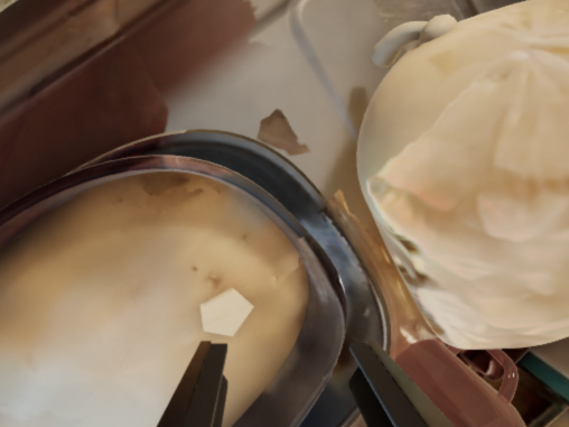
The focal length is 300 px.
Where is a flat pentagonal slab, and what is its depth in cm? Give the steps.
Location: (222, 317)
Opposite edges: (208, 331), (236, 291)
Size in the image = √((236 − 208)² + (331 − 291)²) = 49 px
True size ≈ 3.7 cm
Distance from the camera = focal length × true size ÷ size in the image = 300 × 3.7 ÷ 49 = 22.7 cm
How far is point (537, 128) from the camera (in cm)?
10.5
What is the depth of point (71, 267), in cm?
20.6
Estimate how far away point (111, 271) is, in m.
0.21
